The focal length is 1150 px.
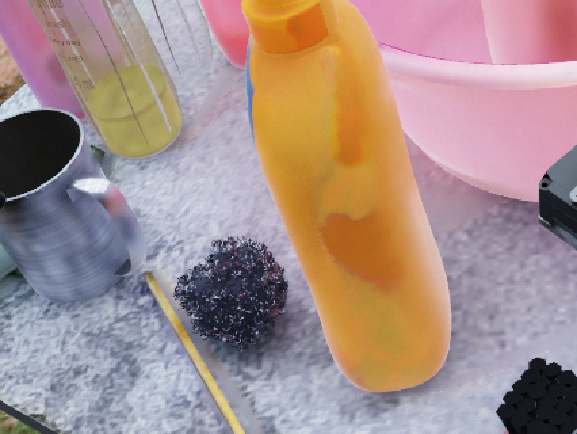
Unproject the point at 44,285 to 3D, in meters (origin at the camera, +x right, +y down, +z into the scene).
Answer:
(-0.150, 0.043, 0.720)

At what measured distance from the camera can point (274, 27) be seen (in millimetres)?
485

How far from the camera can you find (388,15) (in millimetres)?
783

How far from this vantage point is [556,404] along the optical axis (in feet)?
1.751

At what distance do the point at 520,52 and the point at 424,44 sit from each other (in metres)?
0.141

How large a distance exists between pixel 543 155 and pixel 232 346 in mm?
202

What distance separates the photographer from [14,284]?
747 millimetres

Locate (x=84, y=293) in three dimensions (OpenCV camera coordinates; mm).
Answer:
(-126, 48, 723)

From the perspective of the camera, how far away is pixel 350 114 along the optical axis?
1.596 feet

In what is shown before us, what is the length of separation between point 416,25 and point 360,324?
12.24 inches

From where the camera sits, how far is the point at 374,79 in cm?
50.4

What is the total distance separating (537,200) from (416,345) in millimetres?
147

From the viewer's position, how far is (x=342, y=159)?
1.611 feet

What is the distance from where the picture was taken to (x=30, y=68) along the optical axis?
2.698ft
